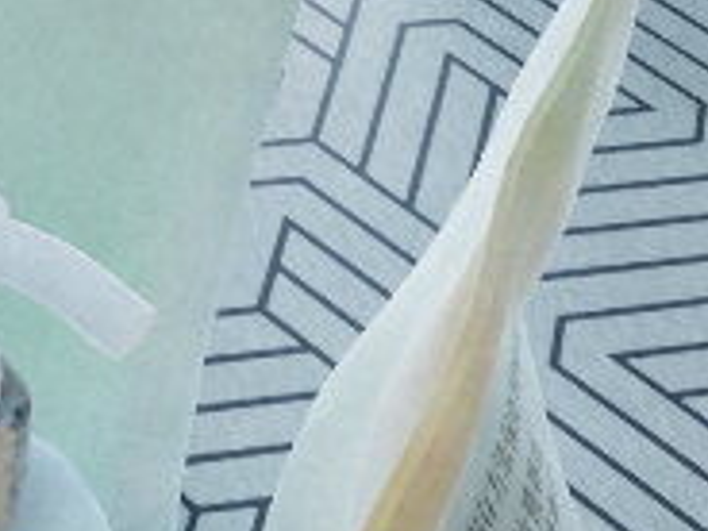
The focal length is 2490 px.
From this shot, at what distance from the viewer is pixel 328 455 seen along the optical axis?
0.915 ft

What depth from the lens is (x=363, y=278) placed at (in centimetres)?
54.1

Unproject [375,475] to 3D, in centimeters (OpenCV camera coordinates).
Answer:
(0.2, 2.0, 23.7)

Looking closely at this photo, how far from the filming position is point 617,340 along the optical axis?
536mm

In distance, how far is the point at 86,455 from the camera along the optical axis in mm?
431

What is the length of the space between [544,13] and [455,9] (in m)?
0.023

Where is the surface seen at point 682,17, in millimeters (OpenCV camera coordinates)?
(84, -63, 632)

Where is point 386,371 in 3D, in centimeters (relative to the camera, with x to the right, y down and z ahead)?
(0.4, 1.2, 28.1)

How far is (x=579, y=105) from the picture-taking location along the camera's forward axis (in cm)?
24.6

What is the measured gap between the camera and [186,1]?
384mm

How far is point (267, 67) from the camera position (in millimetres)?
396

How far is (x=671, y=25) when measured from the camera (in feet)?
2.063

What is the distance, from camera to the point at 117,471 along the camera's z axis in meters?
0.435
